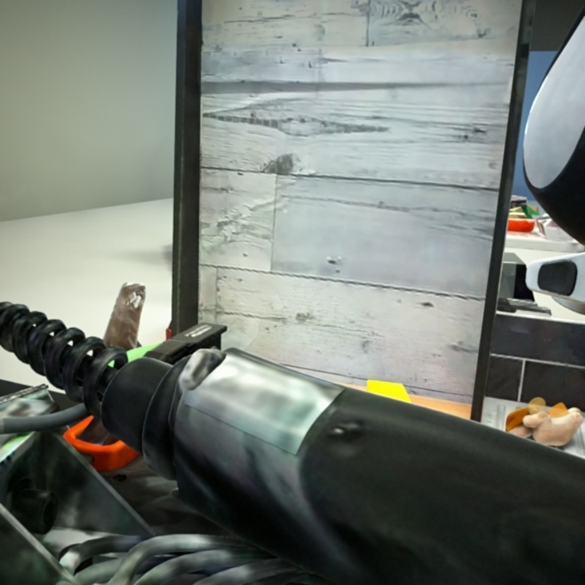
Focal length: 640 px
| the pale pink toy at [541, 426] depth | 599 mm |
| depth difference (point [476, 155] farther than point [250, 427]) | 471 mm |
| less depth (point [257, 413] vs point [364, 341]) | point [257, 413] |
| point [228, 514] z distance from camera | 175 mm |
| point [185, 87] depth (from camera) | 683 mm |
| depth at point [436, 211] | 661 mm |
| point [476, 155] ↔ the pale pink toy at [541, 426] distance | 267 mm |
